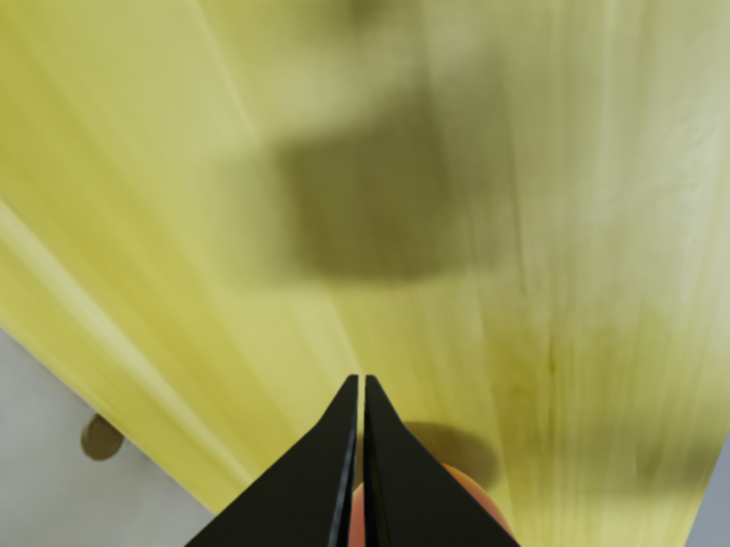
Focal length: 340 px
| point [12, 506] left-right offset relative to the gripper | Left by 21 centimeters |
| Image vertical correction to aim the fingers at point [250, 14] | Up |
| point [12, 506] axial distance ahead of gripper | 4 centimeters |
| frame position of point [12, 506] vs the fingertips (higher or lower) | Lower |
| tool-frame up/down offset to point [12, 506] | Down by 13 centimeters |
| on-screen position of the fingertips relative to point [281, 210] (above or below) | Below |
